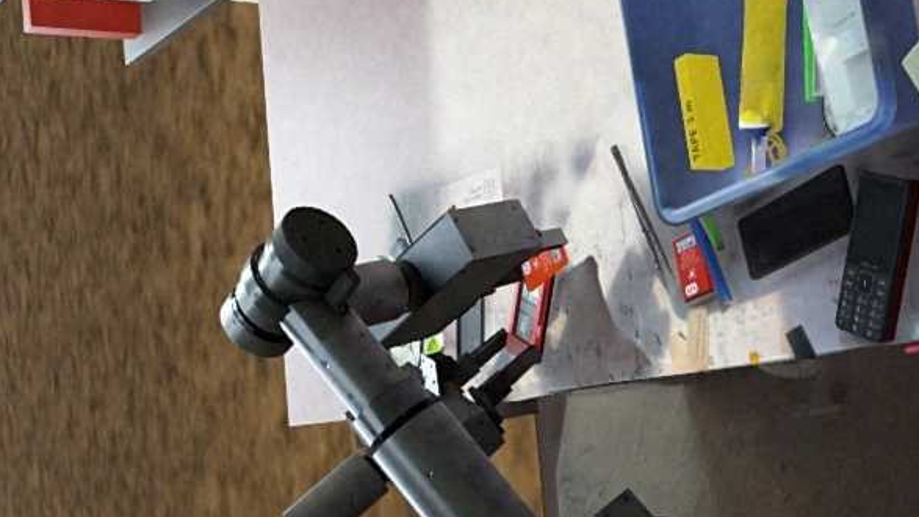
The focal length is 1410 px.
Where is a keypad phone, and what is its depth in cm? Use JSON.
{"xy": [879, 195], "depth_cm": 95.3}
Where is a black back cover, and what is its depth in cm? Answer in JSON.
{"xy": [778, 229], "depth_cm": 104.6}
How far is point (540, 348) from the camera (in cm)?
133.0
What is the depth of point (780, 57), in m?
1.020
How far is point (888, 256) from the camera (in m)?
0.950
